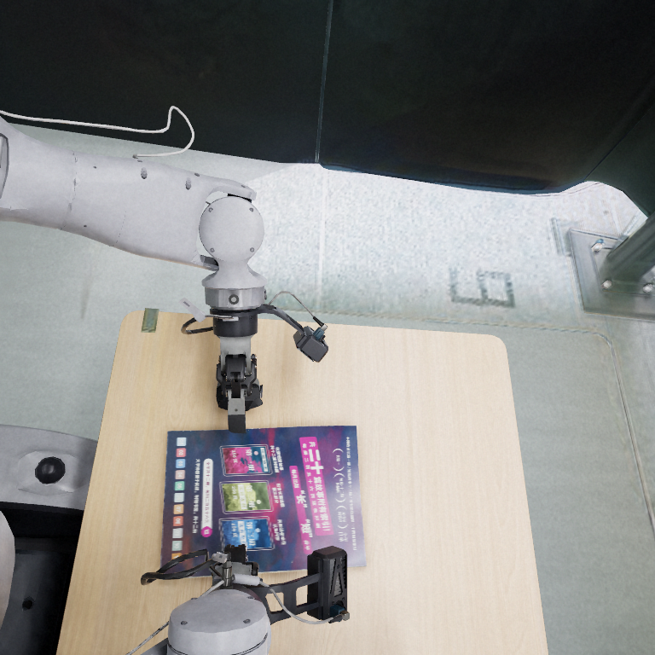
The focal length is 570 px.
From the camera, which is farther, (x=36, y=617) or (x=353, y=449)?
(x=36, y=617)

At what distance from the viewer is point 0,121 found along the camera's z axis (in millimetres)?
503

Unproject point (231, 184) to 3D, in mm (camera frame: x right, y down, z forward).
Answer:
(-111, -166, 657)

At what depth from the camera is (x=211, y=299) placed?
0.692m

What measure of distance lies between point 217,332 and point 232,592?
1.022 ft

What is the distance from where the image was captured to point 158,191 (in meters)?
0.596

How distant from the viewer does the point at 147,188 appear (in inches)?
23.23

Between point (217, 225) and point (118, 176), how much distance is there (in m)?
0.119

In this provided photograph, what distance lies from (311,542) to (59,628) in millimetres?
688

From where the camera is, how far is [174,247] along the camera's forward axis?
626mm

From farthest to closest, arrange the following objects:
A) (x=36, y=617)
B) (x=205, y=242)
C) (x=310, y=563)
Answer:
(x=36, y=617) > (x=205, y=242) > (x=310, y=563)

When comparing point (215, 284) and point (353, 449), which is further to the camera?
point (353, 449)

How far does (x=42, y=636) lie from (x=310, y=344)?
2.510ft

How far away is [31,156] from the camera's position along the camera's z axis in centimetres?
52.9

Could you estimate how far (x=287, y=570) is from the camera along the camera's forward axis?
0.717 m

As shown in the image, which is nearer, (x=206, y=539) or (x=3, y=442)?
(x=206, y=539)

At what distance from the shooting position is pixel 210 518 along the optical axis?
732 millimetres

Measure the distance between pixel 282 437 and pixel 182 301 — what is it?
24.1 centimetres

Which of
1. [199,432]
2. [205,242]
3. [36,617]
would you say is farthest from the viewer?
[36,617]

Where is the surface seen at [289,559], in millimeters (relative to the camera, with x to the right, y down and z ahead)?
(-48, 297, 723)

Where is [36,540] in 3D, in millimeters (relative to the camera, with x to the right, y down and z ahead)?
(-594, 434, 1155)

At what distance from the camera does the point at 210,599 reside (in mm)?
459

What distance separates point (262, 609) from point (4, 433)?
797 mm
